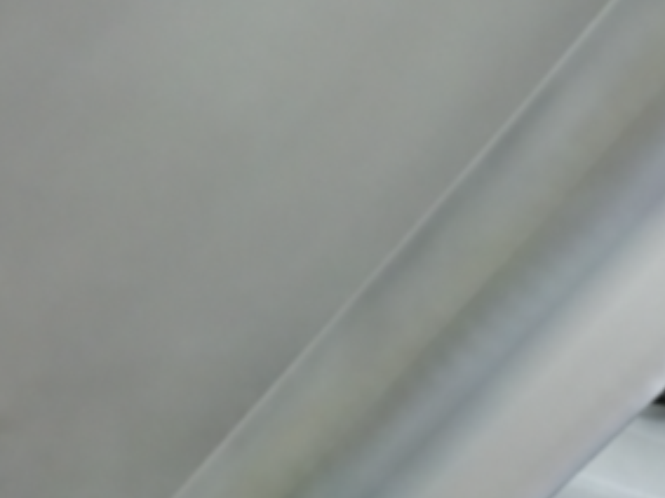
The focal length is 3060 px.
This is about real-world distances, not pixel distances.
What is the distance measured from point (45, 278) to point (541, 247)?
9.3cm

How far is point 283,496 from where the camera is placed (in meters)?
0.29

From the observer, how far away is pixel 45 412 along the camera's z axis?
0.36 metres

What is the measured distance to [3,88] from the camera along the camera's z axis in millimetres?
313

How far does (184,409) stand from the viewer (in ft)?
1.18

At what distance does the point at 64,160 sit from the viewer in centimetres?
32.3

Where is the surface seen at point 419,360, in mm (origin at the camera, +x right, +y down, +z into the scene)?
(8, 10, 273)

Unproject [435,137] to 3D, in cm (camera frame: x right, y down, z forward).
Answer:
(1.1, -1.2, 31.8)

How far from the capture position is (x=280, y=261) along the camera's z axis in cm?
33.6

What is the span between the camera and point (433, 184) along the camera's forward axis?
0.33 meters

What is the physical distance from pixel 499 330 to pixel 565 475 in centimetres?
2.4

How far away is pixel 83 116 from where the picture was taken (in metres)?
0.32

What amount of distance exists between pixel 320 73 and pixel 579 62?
5.9 centimetres

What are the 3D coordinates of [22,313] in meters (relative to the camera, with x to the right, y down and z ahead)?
(-0.035, 0.007, 0.345)

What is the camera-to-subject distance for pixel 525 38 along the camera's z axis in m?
0.30
